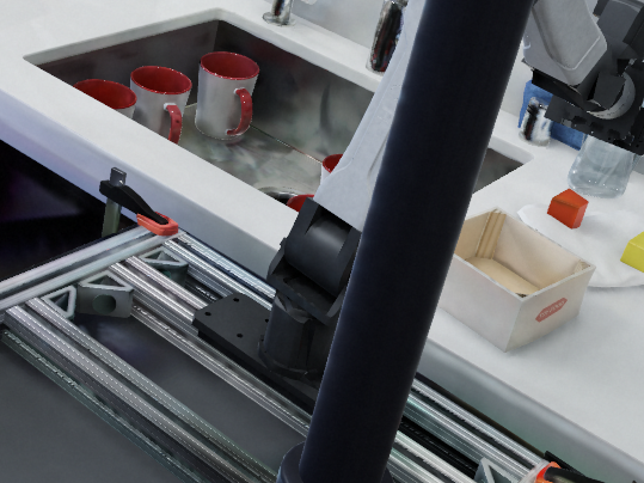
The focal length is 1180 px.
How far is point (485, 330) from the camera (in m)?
1.16
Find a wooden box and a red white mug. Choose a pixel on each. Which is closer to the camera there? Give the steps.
Wooden box: pixel (519, 294), depth ≈ 112.7 cm
Red white mug: pixel (220, 110), depth ≈ 178.3 cm
Depths: 112.7 < 178.3
Closer: wooden box
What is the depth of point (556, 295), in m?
1.17
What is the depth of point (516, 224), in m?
1.26
